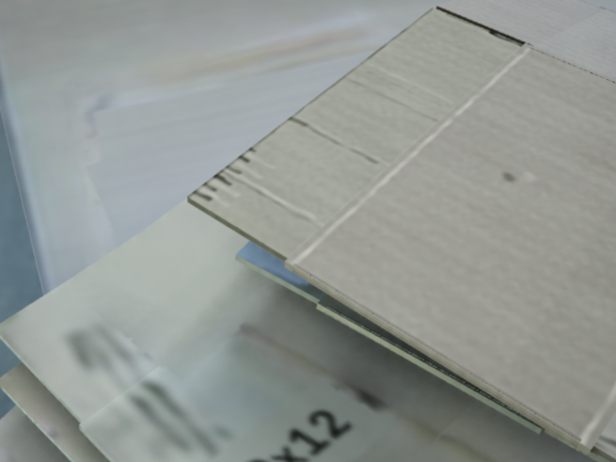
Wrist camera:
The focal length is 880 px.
Say the depth of the spot at pixel (460, 399). In metres, please. Leave out the unit. 0.313
How far is the spot at pixel (593, 142) from me, looking through this camera in metres? Leave out the unit. 0.333
Which lies at the greater depth: the spot at pixel (346, 36) or the spot at pixel (326, 402)? spot at pixel (346, 36)
The spot at pixel (605, 104) is how far from the camera in metres? Leave out the unit. 0.349
Range to the spot at pixel (128, 270) in metres? Leave out the unit. 0.351
What's the depth of the spot at pixel (34, 414) in this frame in metres? Leave out the unit. 0.323
